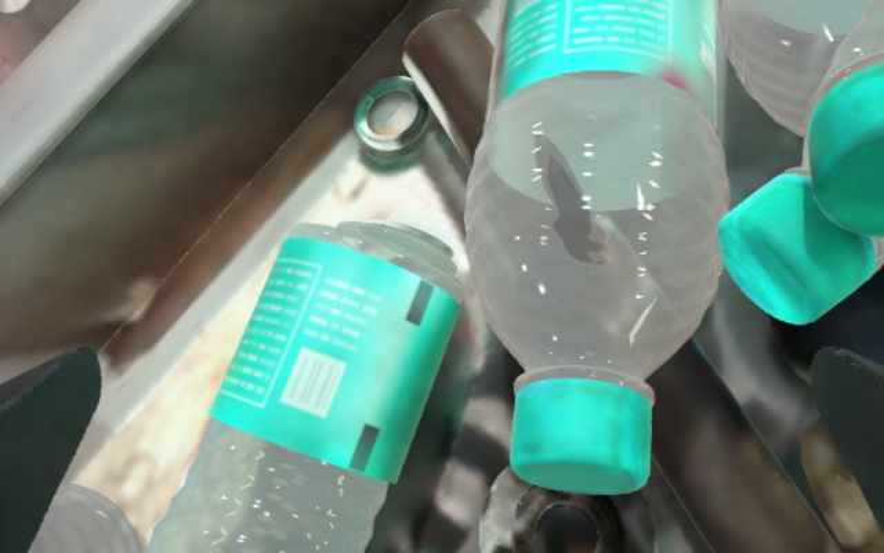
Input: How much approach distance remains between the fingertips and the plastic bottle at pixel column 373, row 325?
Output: 10.0 cm.
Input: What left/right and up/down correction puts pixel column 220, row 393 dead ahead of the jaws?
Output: 6.5 cm to the left, 7.4 cm down.
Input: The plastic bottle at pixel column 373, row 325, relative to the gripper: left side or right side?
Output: Left.
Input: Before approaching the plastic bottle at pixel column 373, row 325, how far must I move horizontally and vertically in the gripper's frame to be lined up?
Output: 2.1 cm to the left, 5.2 cm down.
